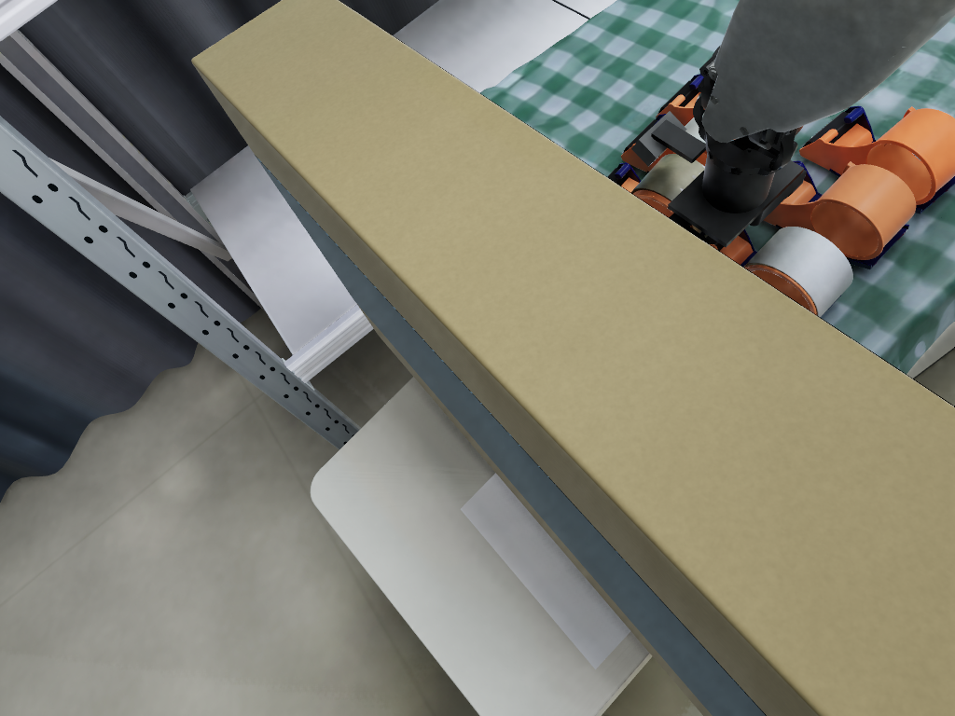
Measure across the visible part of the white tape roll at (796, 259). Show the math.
Actual size: about 8.0 cm
Edges: (768, 241), (844, 291)
Apparent size = sqrt((844 - 768)^2 + (291 - 241)^2) = 91 px
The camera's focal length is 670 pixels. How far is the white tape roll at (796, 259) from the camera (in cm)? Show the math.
Distance from the camera = focal length * actual size / apparent size = 670 * 8.0 / 91 = 58.9 cm
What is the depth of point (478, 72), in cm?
111.0
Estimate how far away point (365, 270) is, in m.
0.456
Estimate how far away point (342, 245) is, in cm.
47.0
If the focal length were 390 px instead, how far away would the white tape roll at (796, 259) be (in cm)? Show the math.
Distance from the camera = focal length * actual size / apparent size = 390 * 8.0 / 91 = 34.3 cm
